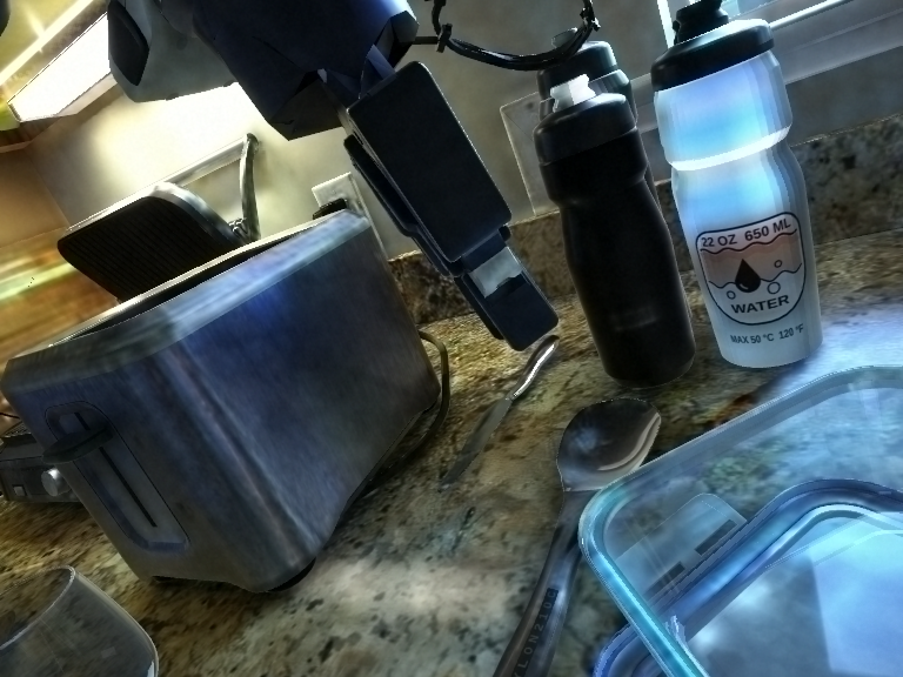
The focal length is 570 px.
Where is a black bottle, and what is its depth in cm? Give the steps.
Position in the image: (609, 245)
Edges: (588, 149), (658, 385)
Size in the image = √((658 − 588)² + (385 − 149)²) = 246 px
True size ≈ 17.6 cm
Depth = focal length × true size ÷ size in the image = 570 × 17.6 ÷ 246 = 40.8 cm
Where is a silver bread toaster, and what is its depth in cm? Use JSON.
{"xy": [239, 475], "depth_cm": 34.0}
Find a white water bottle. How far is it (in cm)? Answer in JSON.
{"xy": [734, 210], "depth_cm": 35.3}
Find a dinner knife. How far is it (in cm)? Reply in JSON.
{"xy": [494, 416], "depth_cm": 47.2}
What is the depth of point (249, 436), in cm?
34.6
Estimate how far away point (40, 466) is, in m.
0.638
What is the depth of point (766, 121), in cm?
33.3
